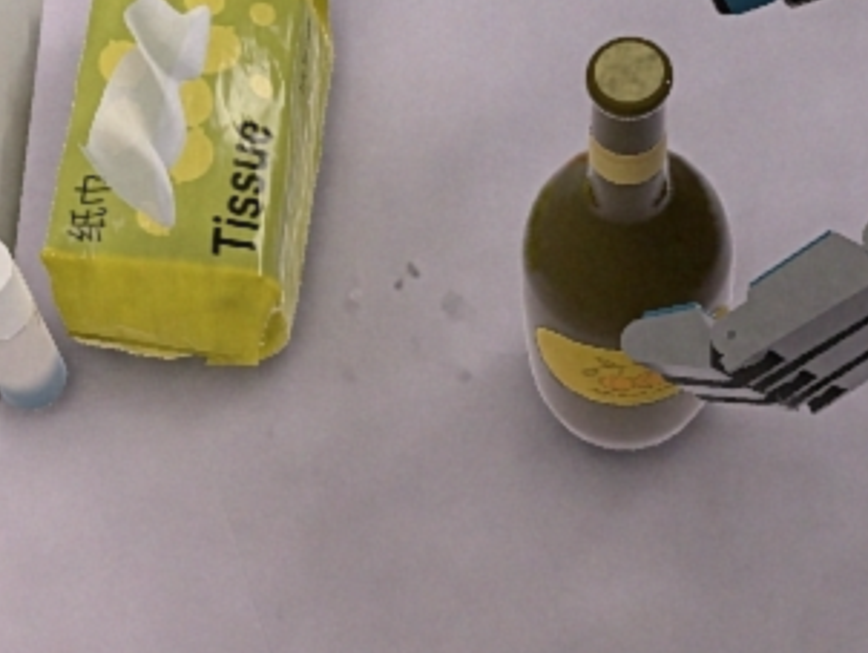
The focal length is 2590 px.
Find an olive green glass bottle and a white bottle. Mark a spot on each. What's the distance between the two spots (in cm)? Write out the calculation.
Olive green glass bottle: at (639, 231), depth ≈ 97.2 cm
White bottle: at (35, 375), depth ≈ 115.0 cm
Difference in the image plane ≈ 24.2 cm
Depth difference = 115.0 − 97.2 = 17.8 cm
Total distance = √(difference in the image plane² + depth difference²) = √(24.2² + 17.8²) = 30.0 cm
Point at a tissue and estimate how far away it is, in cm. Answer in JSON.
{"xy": [162, 56], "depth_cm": 110.4}
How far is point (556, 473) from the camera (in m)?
1.13
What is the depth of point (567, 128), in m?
1.19
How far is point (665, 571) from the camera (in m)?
1.11
